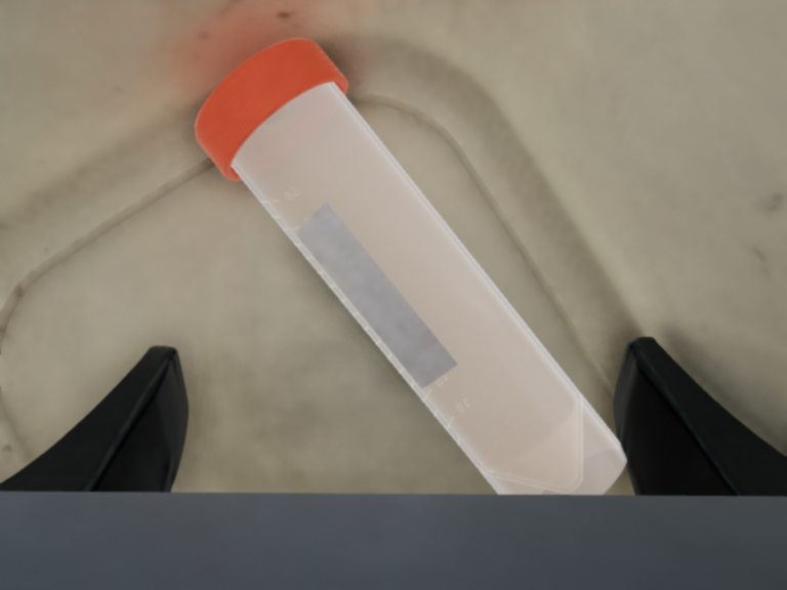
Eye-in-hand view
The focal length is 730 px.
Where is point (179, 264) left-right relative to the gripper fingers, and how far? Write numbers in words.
Left two inches
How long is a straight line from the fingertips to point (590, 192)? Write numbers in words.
Two inches
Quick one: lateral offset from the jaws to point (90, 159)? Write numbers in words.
Left three inches
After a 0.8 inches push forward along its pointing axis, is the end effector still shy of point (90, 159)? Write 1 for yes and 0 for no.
1
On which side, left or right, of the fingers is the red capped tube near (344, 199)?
Left
